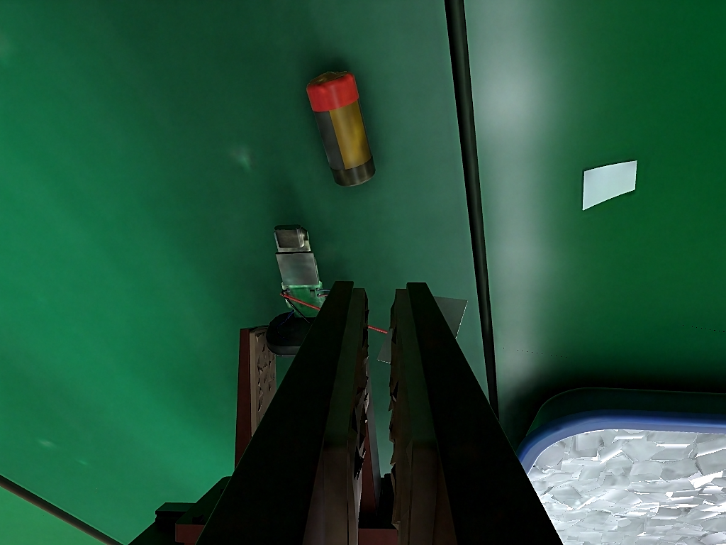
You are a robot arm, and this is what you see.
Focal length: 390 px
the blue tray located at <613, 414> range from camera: 18.3 cm
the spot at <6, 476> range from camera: 32.6 cm
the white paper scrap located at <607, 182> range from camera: 14.6 cm
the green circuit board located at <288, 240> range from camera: 13.1 cm
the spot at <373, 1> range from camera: 11.7 cm
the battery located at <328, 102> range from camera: 12.0 cm
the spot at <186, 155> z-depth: 14.9 cm
